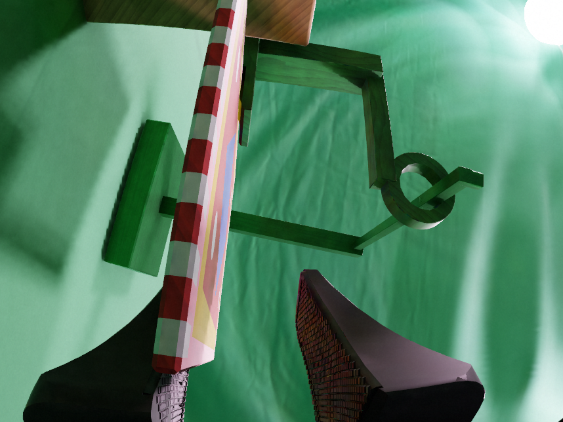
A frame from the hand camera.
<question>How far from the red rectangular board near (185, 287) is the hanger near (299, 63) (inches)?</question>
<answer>Somewhere around 5.9 inches.</answer>
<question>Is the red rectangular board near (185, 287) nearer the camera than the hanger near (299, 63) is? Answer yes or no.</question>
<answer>Yes</answer>
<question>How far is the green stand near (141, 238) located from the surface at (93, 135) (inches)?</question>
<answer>About 3.5 inches, straight-line.</answer>
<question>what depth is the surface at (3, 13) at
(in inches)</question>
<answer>It's about 3.9 inches away.</answer>
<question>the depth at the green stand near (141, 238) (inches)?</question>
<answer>10.2 inches or so.</answer>
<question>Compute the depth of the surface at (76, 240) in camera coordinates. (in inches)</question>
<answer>It's about 7.9 inches away.</answer>
